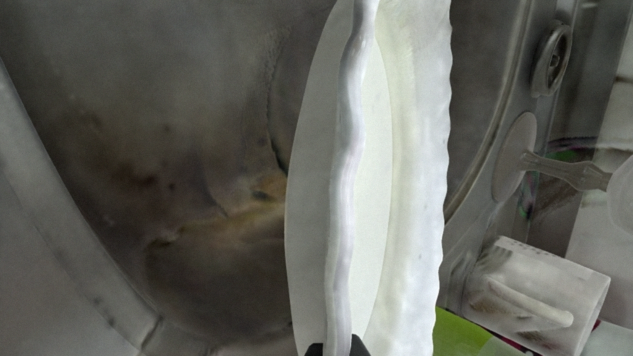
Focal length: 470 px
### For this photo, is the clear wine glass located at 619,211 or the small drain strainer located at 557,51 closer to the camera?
The clear wine glass

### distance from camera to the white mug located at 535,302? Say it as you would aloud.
Thirty-four centimetres

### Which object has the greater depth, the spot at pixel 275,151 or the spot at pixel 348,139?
The spot at pixel 275,151

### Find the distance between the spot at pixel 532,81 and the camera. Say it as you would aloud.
Thirty-seven centimetres

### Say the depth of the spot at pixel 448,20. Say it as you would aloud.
Twenty-five centimetres

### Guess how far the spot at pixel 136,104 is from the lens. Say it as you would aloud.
Twenty-four centimetres

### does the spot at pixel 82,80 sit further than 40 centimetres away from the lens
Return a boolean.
False

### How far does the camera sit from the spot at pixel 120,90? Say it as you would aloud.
Twenty-three centimetres

